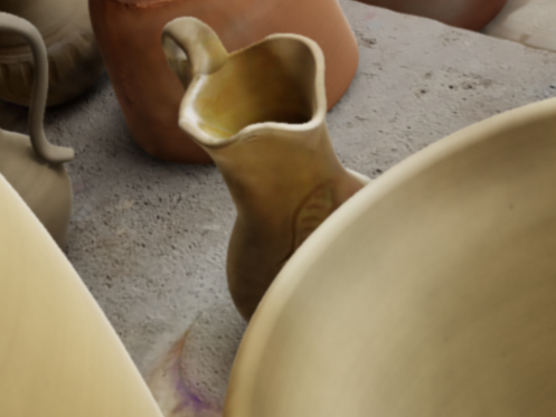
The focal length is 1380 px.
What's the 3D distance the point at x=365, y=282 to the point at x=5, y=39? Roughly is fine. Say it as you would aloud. thirty-four inches
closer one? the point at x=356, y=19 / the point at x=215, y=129 the point at x=215, y=129
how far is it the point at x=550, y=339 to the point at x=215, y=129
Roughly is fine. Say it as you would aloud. fourteen inches
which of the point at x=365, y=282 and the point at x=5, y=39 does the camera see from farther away the point at x=5, y=39
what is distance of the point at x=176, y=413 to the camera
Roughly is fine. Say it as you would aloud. forty-seven inches
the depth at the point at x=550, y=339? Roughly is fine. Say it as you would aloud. thirty-five inches
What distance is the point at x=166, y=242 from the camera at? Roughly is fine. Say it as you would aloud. fifty-four inches
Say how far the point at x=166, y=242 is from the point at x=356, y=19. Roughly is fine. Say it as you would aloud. fifteen inches
